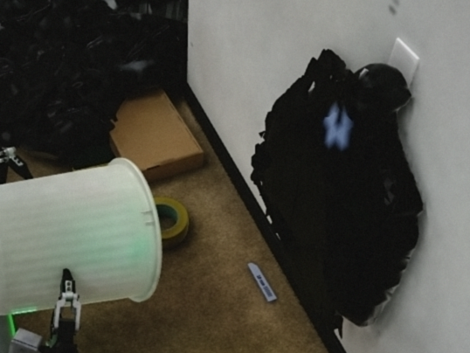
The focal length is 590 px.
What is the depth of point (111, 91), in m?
1.57
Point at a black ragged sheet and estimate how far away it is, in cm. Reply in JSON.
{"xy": [304, 186], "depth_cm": 91.6}
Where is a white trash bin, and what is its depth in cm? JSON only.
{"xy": [58, 226], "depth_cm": 91.8}
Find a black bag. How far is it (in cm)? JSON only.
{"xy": [27, 134], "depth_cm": 151.7}
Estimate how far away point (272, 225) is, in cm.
107.8
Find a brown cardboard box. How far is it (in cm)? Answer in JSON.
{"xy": [148, 126], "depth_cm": 153.9}
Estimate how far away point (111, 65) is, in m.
1.58
